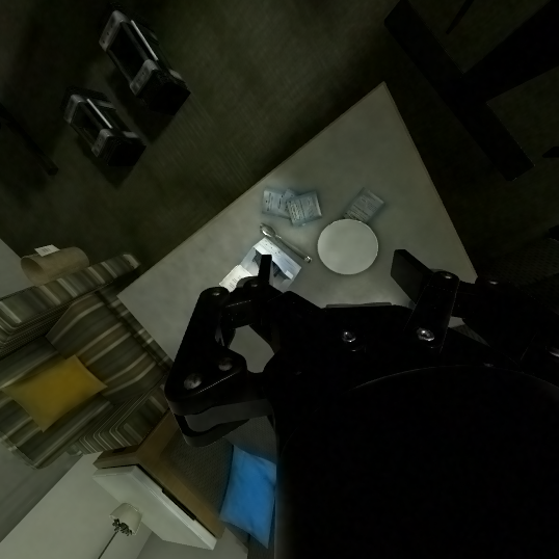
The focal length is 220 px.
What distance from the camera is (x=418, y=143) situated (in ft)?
2.440

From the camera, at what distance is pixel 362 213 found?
0.490m

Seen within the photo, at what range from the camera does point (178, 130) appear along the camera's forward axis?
1.007 meters

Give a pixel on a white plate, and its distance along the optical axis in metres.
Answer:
[355,238], 0.519 metres

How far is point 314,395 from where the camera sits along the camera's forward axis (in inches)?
2.64

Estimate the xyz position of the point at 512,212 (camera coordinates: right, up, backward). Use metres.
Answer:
(0.838, 0.246, -0.749)

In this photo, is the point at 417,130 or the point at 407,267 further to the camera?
the point at 417,130

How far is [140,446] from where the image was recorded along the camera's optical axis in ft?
3.741

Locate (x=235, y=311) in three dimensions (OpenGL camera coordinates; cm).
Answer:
(-2.1, -1.4, -11.5)

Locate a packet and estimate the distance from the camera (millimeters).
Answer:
(365, 209), 484 millimeters

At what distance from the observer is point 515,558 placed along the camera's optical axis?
0.025m

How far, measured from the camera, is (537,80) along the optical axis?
583 millimetres

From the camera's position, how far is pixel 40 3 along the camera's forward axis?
0.943 meters

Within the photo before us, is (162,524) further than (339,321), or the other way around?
(162,524)

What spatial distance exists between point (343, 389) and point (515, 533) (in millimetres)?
43

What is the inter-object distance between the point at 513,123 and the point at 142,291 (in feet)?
4.556

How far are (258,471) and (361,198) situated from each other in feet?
4.275

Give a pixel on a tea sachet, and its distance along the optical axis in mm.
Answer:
(300,214), 534 mm

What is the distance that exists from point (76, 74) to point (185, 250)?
1171 mm

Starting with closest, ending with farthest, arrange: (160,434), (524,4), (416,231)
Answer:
(416,231) < (524,4) < (160,434)
